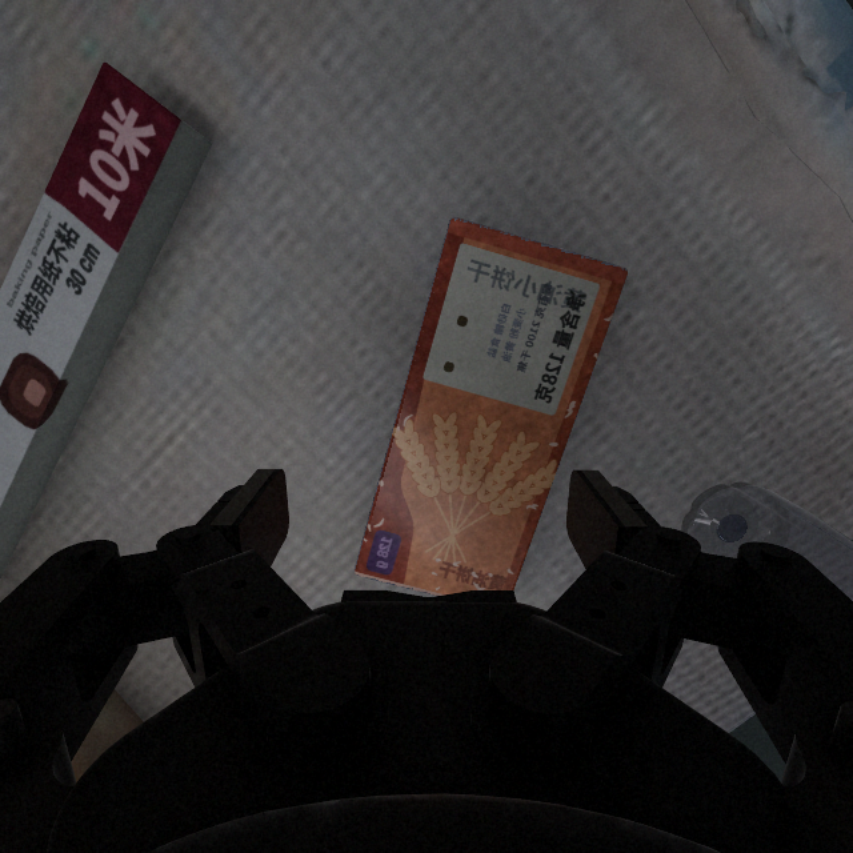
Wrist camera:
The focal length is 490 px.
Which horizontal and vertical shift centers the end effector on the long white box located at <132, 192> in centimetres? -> 14.7 cm to the left and 10.4 cm up
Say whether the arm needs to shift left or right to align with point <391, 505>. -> Left
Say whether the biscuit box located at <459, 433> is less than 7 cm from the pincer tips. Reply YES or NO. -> NO
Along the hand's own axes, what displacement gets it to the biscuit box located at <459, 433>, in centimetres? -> 1.7 cm to the right, 1.6 cm down and 10.7 cm forward
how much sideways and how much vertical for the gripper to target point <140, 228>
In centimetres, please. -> 14.9 cm to the left and 8.7 cm up
